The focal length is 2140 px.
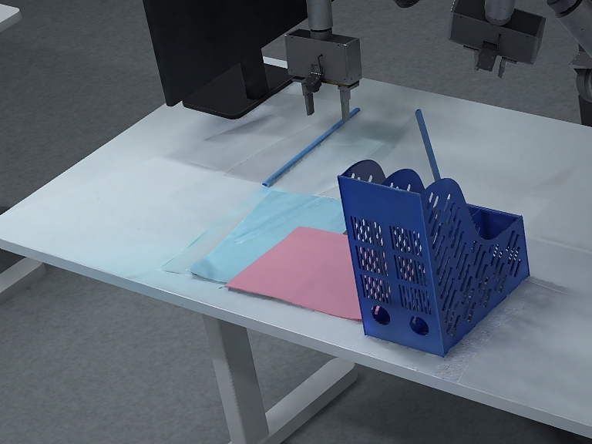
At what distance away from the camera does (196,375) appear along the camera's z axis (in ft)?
16.253

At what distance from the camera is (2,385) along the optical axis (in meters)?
5.059

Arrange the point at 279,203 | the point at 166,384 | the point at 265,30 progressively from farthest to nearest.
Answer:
the point at 166,384
the point at 265,30
the point at 279,203

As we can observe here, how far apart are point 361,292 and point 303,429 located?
120.0 centimetres

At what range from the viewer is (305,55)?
164.52 inches

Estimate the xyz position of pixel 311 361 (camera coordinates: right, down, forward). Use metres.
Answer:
(0.035, 0.322, 4.919)

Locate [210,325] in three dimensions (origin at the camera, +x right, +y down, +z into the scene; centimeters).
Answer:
(-17.9, 21.6, 446.0)

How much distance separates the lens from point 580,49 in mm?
4148

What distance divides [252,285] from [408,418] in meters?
0.991

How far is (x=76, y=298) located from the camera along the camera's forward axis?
5339 mm

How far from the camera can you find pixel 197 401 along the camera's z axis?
4862mm

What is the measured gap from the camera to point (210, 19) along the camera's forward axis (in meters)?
4.211

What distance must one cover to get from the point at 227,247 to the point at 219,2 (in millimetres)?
564

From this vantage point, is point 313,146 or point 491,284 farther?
point 313,146

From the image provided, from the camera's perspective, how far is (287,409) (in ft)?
15.445

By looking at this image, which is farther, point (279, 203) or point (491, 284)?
point (279, 203)

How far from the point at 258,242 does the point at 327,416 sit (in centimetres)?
90.6

